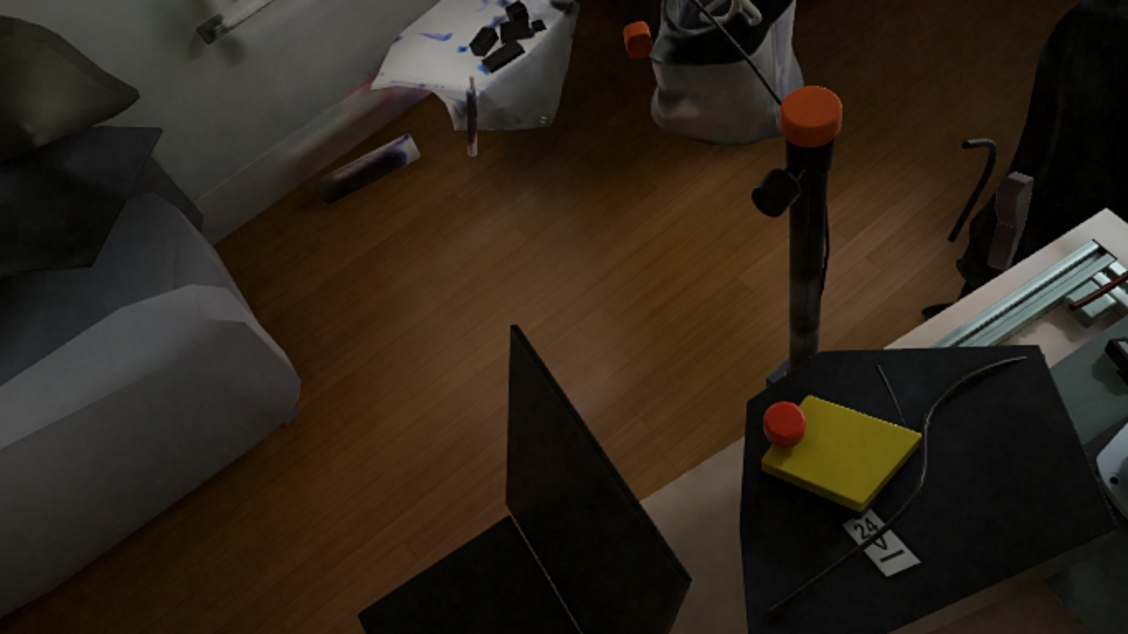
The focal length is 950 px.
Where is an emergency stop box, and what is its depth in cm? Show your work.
Pixel: (816, 449)
Edge pixels: (764, 431), (888, 488)
Span in pixels = sqrt((888 - 764)^2 + (488 - 431)^2) = 136 px
Real span: about 12.7 cm
Distance = focal length * real span / span in pixels = 950 * 12.7 / 136 = 88.7 cm
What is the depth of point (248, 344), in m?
1.821
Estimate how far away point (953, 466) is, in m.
0.906
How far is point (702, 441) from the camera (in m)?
1.910
